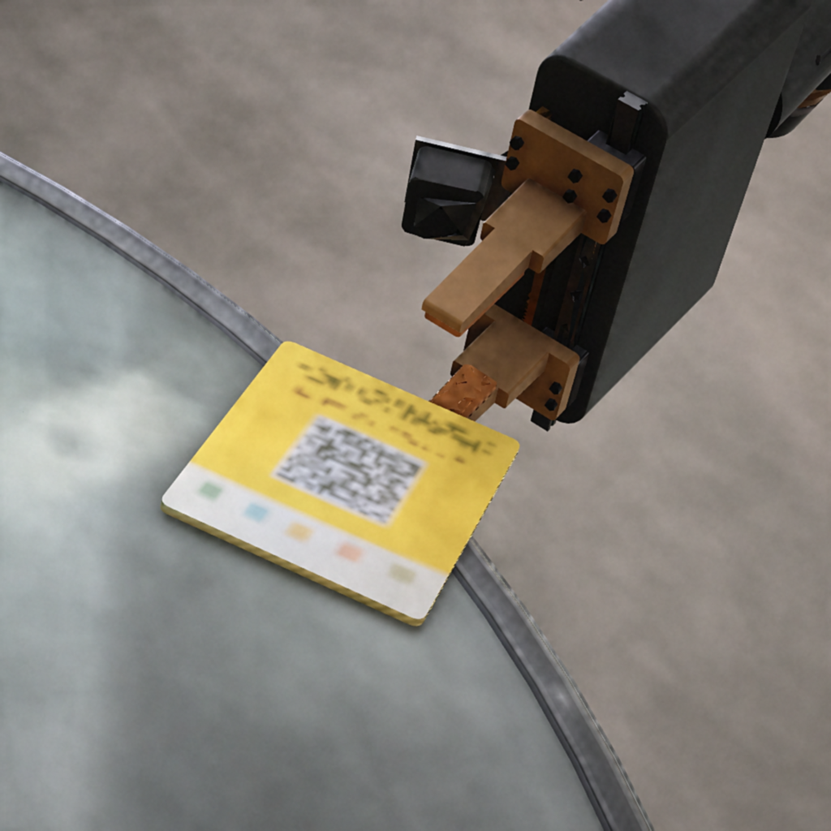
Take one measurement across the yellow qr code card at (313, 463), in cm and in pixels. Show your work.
True size ≈ 7.8 cm
Opposite edges: (220, 421), (471, 536)
Apparent size = √((471 − 220)² + (536 − 421)²) = 276 px
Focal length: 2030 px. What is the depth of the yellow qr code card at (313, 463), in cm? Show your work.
Distance = focal length × true size ÷ apparent size = 2030 × 7.8 ÷ 276 = 57.4 cm
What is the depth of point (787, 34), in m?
0.626
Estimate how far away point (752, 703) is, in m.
1.572
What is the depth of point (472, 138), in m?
2.079
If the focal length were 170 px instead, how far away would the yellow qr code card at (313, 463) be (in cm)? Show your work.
Distance = focal length × true size ÷ apparent size = 170 × 7.8 ÷ 276 = 4.8 cm
